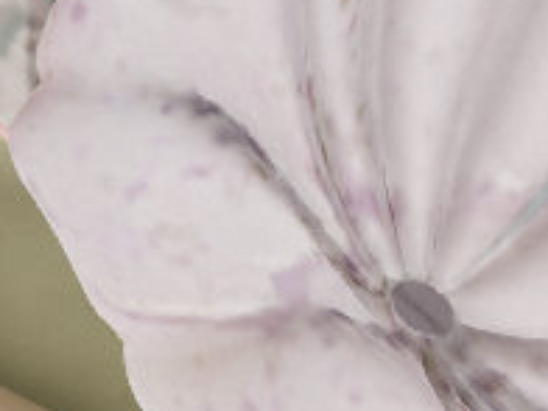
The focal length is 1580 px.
checking depth order, the spot at pixel 202,79 or the spot at pixel 188,378 nearer the camera?
=> Looks like the spot at pixel 202,79.
What's the depth to the spot at pixel 278,48, in centimetres?
=> Roughly 11.7 cm.
Estimate the camera's range to the spot at pixel 46,102. Report lengths in centimetres.
=> It's 13.2 cm away.
Give me the depth of the spot at pixel 518,169. Report lengths in centimetres.
=> Estimated at 13.0 cm.
please estimate depth for the spot at pixel 527,60
Report lengths in centimetres.
=> The spot at pixel 527,60 sits about 12.6 cm away.
